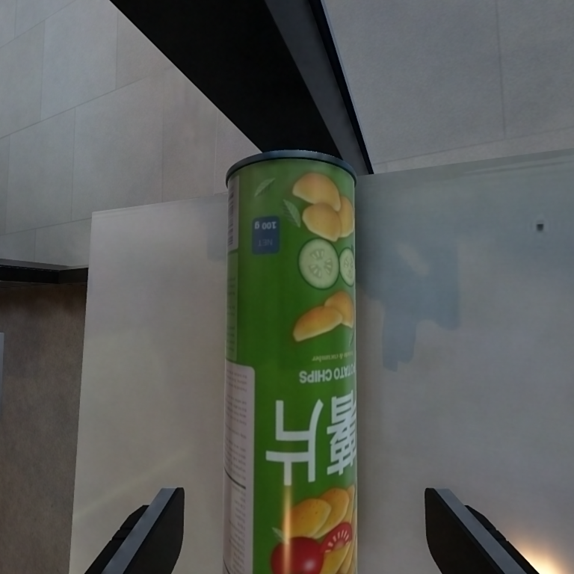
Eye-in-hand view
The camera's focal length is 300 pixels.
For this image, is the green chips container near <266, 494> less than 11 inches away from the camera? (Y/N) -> Y
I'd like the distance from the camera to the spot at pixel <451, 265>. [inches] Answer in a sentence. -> Seen from the camera, the spot at pixel <451, 265> lies at a depth of 6.3 inches.
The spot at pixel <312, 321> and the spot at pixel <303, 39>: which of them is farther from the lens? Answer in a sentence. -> Of the spot at pixel <312, 321> and the spot at pixel <303, 39>, the one with the larger depth is the spot at pixel <303, 39>.
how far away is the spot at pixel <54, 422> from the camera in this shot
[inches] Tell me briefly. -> The spot at pixel <54, 422> sits 57.0 inches from the camera.
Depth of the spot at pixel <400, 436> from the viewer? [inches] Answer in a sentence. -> As far as I can tell, the spot at pixel <400, 436> is 6.5 inches from the camera.
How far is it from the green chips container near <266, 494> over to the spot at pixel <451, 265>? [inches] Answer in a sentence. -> From the green chips container near <266, 494> to the spot at pixel <451, 265> it is 5.6 inches.
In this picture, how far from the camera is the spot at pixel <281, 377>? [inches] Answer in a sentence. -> The range from the camera to the spot at pixel <281, 377> is 4.8 inches.
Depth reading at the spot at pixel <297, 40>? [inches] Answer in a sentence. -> The spot at pixel <297, 40> lies at roughly 5.4 inches from the camera.
